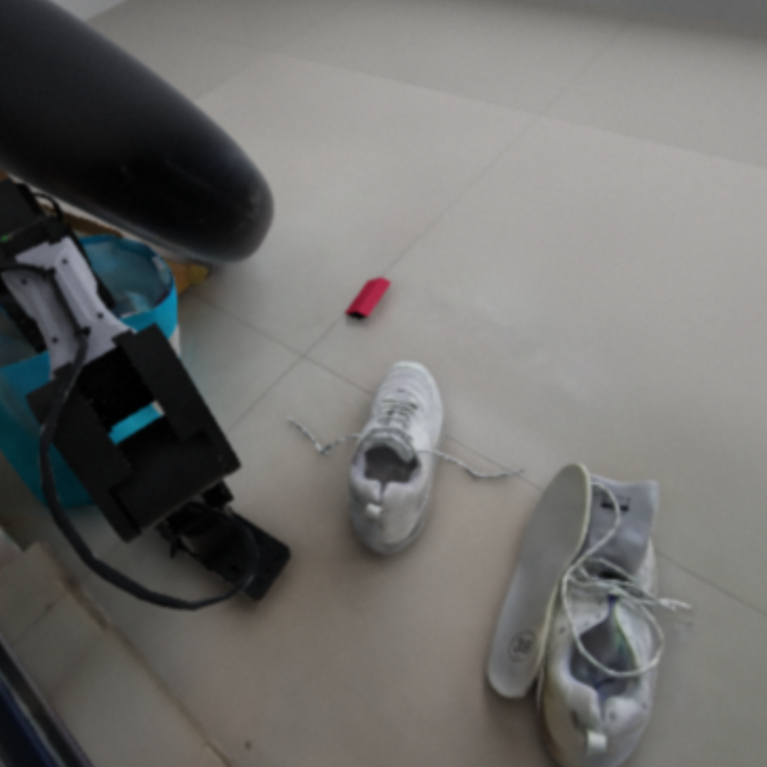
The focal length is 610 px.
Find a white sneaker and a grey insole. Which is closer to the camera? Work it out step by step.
White sneaker: at (616, 658), depth ~ 60.4 cm
Grey insole: at (538, 563), depth ~ 66.9 cm
Compare the depths: 60.4 < 66.9
Closer: white sneaker
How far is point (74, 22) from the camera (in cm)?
59.6
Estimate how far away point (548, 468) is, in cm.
77.1
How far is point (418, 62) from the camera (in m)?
1.559
